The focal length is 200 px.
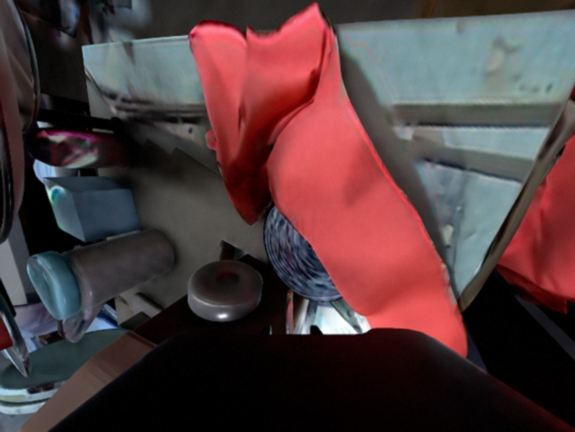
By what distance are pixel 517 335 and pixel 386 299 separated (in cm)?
36.4

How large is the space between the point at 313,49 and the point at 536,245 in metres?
0.475

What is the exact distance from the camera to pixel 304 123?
0.510ft

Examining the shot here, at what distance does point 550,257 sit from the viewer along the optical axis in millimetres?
315

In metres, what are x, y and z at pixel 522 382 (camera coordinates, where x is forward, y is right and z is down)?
(0.250, 0.290, 0.206)

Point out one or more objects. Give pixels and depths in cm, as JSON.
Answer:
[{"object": "thick grey disc", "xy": [214, 294], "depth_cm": 17.0}, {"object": "jar", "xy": [77, 274], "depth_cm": 21.4}, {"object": "blue-grey carton", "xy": [105, 210], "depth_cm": 29.5}]

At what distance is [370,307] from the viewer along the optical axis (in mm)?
156

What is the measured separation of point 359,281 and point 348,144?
98mm

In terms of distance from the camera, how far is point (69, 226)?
0.937 feet

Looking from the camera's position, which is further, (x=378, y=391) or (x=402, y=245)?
(x=402, y=245)

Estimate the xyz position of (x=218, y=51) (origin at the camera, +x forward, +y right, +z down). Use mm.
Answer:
(186, -63, -150)

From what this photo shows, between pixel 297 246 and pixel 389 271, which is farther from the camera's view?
pixel 297 246

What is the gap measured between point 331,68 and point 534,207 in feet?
1.516

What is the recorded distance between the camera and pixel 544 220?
335 millimetres

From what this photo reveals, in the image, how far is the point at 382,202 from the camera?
0.131 meters

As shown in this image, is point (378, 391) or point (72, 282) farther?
point (72, 282)

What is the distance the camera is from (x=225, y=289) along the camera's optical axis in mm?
178

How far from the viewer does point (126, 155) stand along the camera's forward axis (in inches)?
11.62
